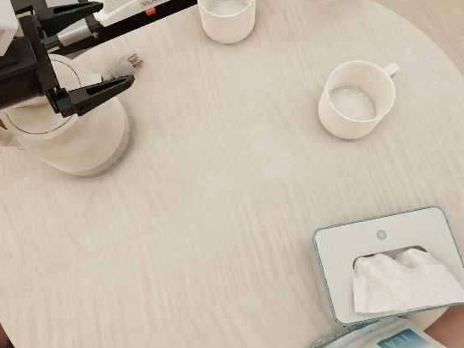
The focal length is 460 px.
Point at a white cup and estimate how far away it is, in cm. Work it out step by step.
Location: (227, 24)
Opposite edges: (198, 2), (255, 2)
Span in the image = 255 - 198 = 57 px
Physical span ≈ 8.8 cm
Distance = focal length · physical span / span in the image = 460 · 8.8 / 57 = 71.0 cm
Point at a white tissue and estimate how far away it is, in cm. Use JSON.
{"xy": [373, 290], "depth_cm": 52.6}
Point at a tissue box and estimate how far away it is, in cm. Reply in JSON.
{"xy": [324, 294], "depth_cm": 57.2}
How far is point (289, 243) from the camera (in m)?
0.657
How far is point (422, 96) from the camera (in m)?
0.704
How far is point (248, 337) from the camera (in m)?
0.624
